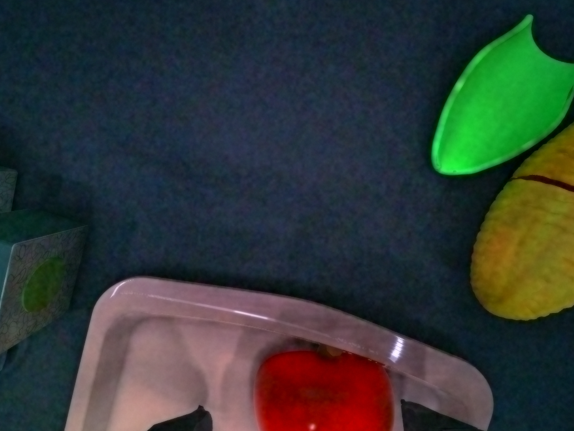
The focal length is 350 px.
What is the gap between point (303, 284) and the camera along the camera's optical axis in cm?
13.5

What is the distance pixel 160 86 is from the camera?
127 mm

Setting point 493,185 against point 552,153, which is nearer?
point 552,153

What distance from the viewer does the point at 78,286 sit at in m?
0.136

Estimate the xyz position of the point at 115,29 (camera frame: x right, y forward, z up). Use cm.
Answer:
(-6.0, 12.5, 6.5)

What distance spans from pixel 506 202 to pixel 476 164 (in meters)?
0.018

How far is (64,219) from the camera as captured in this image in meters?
0.129

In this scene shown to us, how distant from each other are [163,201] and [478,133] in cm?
11.6

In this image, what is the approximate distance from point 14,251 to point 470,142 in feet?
0.480

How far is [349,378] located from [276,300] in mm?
36

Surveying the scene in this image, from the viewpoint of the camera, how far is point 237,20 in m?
0.125

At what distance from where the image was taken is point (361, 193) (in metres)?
0.132

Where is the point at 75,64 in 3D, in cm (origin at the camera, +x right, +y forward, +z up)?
(-7.5, 12.6, 5.3)

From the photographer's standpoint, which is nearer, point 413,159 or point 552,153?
point 552,153

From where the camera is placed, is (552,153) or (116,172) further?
(116,172)

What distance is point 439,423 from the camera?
0.352 feet

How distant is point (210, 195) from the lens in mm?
132
